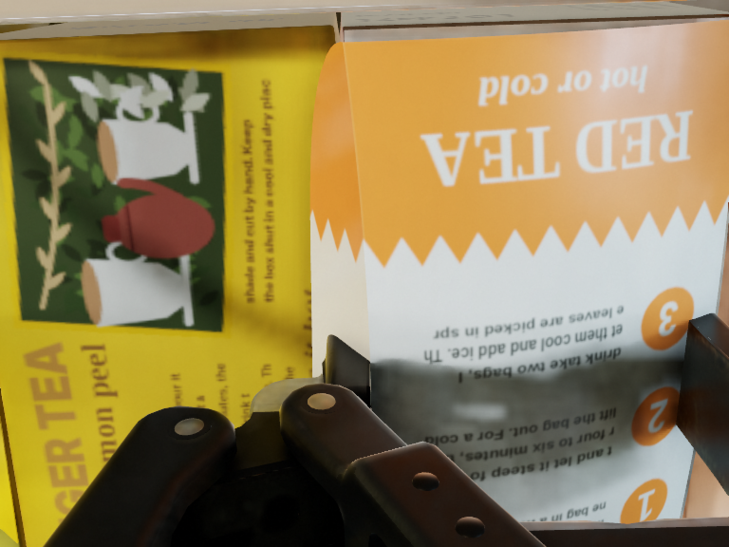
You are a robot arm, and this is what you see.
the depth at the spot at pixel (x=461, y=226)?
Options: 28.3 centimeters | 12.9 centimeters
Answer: 12.9 centimeters
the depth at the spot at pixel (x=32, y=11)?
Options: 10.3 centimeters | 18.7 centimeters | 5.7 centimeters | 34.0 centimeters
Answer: 10.3 centimeters
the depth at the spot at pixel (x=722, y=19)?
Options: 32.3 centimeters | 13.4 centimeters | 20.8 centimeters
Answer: 13.4 centimeters
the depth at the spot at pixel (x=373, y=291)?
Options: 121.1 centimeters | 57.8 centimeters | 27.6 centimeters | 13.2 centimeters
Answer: 13.2 centimeters
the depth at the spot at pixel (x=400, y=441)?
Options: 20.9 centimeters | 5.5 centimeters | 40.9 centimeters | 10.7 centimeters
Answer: 10.7 centimeters
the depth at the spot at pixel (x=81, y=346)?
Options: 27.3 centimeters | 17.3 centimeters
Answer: 17.3 centimeters
